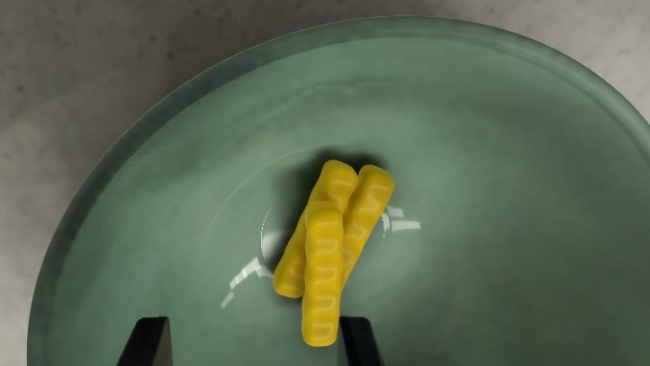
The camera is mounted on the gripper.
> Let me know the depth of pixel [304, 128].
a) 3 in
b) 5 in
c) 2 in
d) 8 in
d
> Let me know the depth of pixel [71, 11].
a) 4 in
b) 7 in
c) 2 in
b
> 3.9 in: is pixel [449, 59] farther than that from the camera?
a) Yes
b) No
a
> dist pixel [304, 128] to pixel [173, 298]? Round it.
3 in
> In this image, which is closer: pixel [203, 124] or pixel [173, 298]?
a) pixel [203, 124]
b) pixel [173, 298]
a
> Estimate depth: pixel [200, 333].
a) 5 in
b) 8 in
b
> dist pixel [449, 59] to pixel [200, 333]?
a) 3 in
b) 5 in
b
